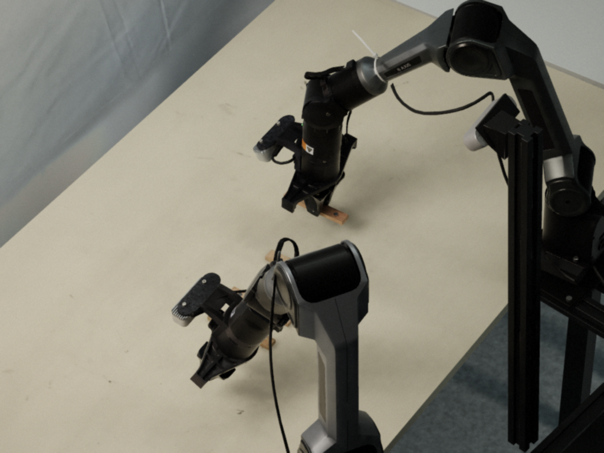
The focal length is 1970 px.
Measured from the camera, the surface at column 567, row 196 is 2.8 metres away.
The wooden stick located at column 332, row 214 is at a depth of 2.9 metres.
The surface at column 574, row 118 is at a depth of 3.1 metres.
